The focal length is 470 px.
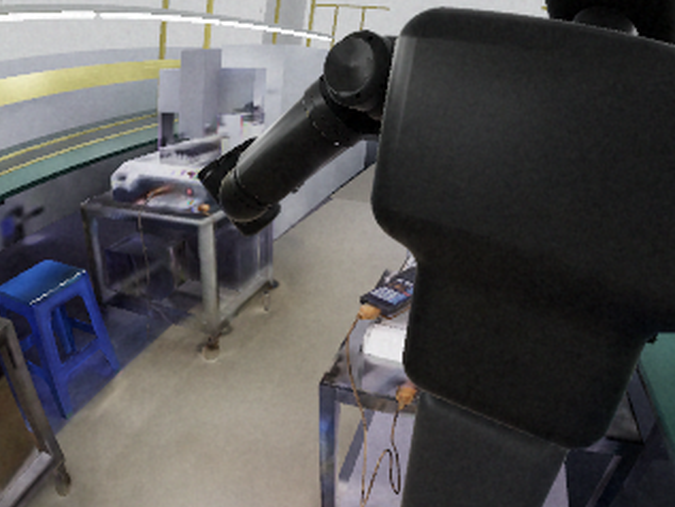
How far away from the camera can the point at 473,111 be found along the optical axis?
34.8cm

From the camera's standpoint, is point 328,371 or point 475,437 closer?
point 475,437

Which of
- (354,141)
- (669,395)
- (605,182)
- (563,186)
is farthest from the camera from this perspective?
(669,395)

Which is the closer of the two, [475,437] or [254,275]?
[475,437]

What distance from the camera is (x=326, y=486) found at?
38.16 inches

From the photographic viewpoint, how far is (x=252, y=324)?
7.042 ft

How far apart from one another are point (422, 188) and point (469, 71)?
10.5cm

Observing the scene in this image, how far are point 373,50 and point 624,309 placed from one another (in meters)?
0.336

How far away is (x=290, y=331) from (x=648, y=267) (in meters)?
1.906

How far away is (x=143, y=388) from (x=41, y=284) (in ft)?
1.834

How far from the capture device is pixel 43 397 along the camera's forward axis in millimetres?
1592

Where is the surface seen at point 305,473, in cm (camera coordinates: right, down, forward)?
(-12.0, 67.2, 134.9)

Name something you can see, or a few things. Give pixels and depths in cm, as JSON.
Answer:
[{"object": "dark handheld controller", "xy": [380, 303], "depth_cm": 87.3}]

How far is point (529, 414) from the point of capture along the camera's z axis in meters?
0.391

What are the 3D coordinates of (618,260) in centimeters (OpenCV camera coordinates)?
(20.2, 0.1, 29.9)

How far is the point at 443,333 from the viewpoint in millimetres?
431

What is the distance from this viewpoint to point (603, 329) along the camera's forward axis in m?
0.334

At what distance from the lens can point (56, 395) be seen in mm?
1469
